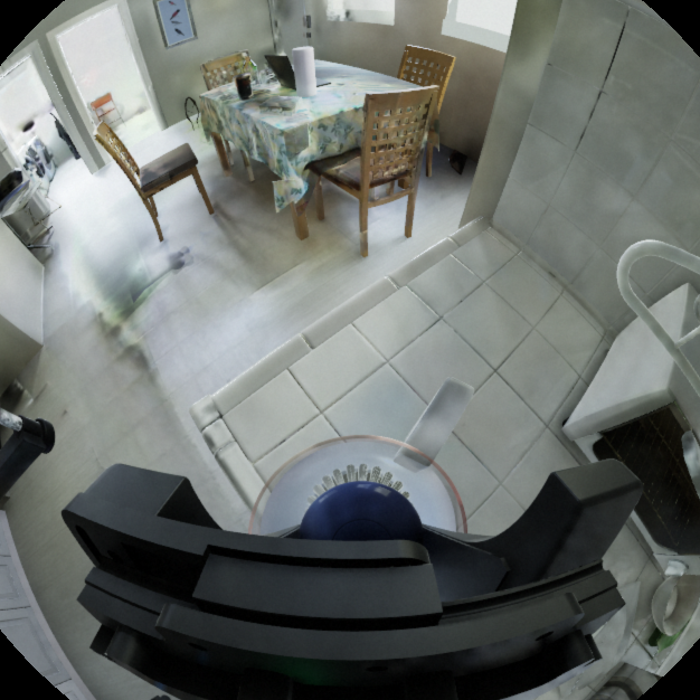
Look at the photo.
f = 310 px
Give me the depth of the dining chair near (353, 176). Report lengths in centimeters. Looks like 132.7 cm.
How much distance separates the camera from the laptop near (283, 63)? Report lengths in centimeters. It's roughly 112.9 cm from the lens.
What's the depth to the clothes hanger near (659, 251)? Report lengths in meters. Roughly 0.083 m.
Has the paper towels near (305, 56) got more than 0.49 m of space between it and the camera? Yep
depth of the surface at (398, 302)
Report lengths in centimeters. Depth: 45.8 cm.
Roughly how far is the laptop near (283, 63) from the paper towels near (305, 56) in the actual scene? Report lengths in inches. Best guess: 8.1 in.
